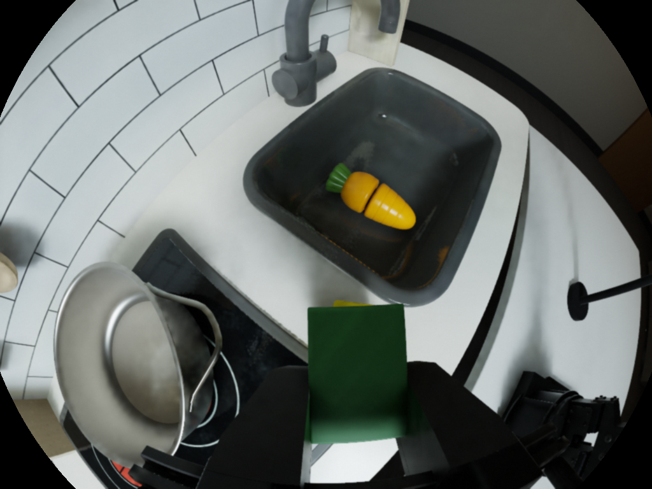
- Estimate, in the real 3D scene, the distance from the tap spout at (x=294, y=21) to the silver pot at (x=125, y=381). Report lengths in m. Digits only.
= 0.305
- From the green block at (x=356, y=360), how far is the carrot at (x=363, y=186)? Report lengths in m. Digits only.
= 0.173
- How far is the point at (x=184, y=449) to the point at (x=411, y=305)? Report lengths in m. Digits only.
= 0.191
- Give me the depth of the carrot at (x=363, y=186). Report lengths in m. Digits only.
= 0.207
